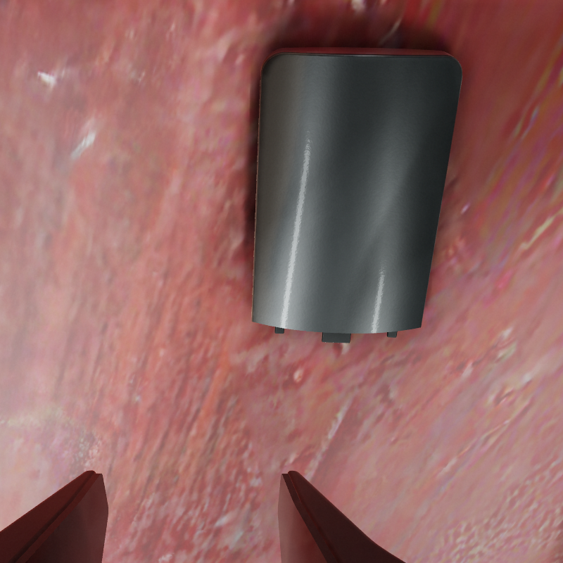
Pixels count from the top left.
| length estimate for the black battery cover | 0.06 m. |
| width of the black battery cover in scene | 0.04 m. |
